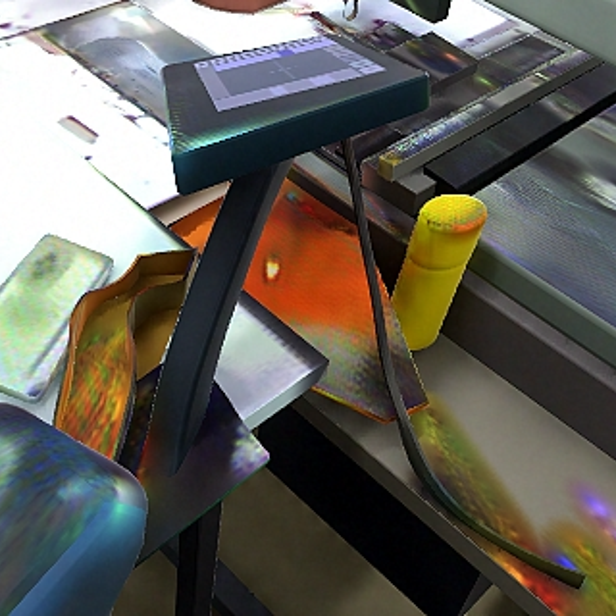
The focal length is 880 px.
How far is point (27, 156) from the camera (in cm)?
101.2
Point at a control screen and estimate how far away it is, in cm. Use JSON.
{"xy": [295, 108], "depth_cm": 73.2}
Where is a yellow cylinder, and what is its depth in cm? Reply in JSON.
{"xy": [441, 231], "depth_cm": 89.8}
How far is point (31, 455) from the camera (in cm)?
61.3
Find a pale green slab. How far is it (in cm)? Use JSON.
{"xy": [33, 345], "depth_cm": 80.0}
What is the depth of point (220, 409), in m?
0.785
